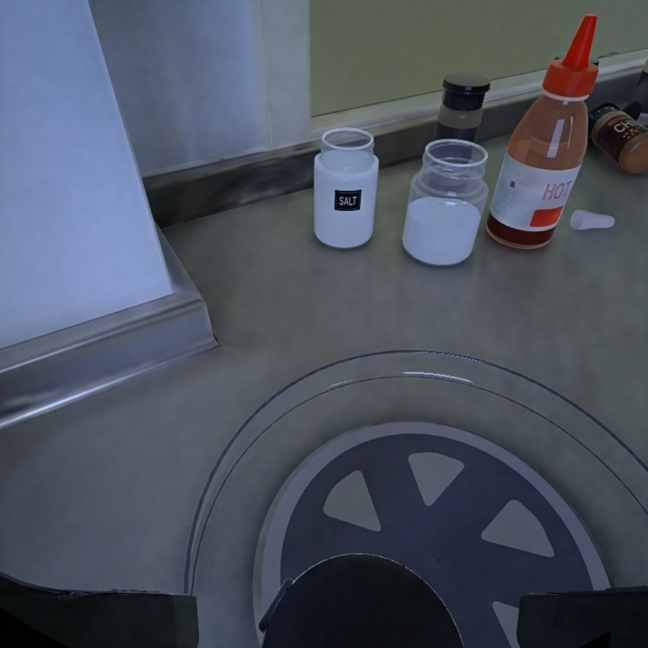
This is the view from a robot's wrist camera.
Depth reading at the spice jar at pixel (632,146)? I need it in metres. 0.486
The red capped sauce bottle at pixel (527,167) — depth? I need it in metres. 0.356
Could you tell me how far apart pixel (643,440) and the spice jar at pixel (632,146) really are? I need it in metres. 0.359
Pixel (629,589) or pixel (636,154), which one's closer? pixel (629,589)
